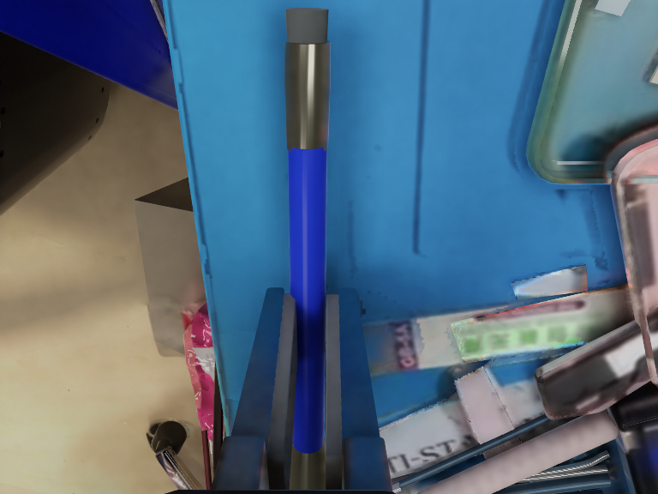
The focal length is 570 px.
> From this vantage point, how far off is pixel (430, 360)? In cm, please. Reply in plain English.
Looks like 18.3 centimeters.
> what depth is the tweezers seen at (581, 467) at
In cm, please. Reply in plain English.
It's 20.1 centimeters away.
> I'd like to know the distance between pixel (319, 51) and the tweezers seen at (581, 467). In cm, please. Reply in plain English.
Approximately 17.2 centimeters.
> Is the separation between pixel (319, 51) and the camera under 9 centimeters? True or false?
false
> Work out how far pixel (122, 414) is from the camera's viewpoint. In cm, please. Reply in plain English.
Somewhere near 115.5 centimeters.
